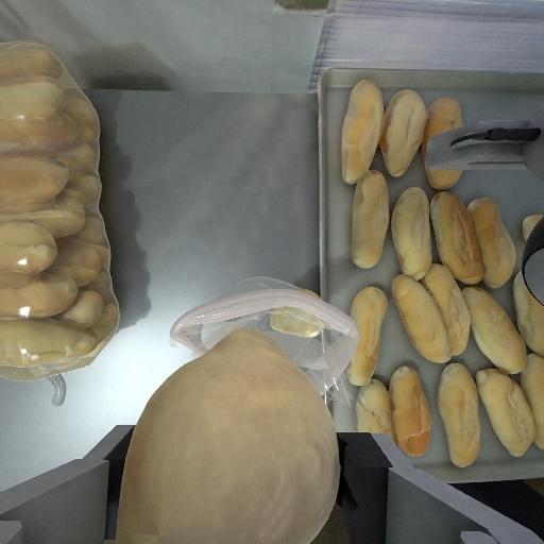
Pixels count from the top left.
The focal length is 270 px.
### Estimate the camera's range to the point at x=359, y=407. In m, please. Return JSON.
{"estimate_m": 0.425}

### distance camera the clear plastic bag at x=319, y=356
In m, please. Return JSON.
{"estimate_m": 0.239}

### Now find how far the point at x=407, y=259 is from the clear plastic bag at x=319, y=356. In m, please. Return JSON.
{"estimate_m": 0.273}

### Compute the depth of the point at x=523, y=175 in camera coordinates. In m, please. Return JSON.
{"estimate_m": 0.469}

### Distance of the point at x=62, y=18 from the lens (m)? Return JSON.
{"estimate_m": 0.421}

